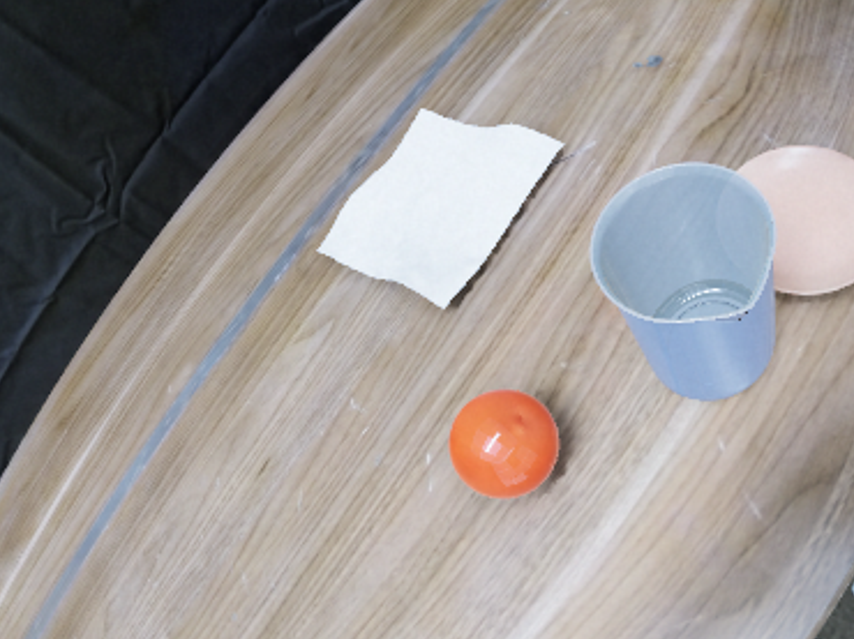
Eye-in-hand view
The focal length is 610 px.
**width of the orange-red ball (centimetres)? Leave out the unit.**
5.2

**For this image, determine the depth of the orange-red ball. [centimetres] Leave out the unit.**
27.0

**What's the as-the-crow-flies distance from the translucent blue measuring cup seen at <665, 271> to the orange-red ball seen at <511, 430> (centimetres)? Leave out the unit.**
11.2

